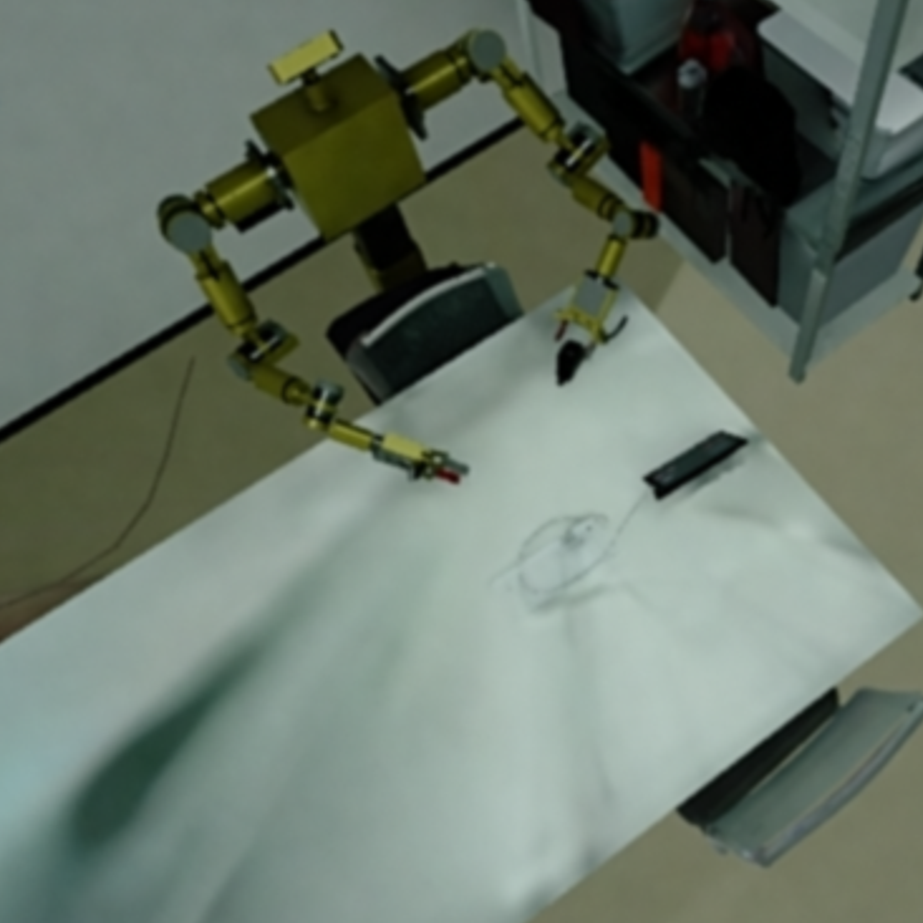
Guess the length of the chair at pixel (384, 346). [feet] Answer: about 1.5 feet
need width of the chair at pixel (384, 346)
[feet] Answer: about 0.8 feet
